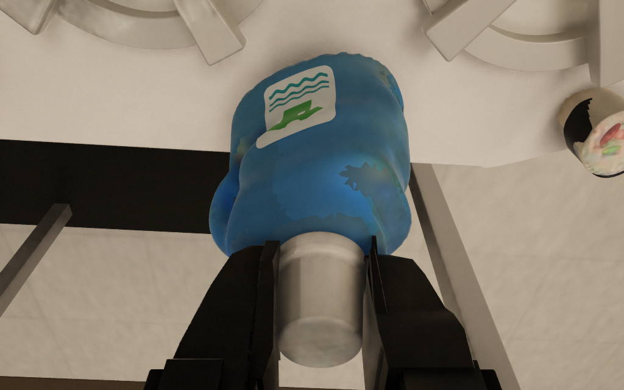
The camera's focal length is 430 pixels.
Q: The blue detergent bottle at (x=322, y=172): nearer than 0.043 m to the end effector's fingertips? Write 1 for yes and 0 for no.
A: 1
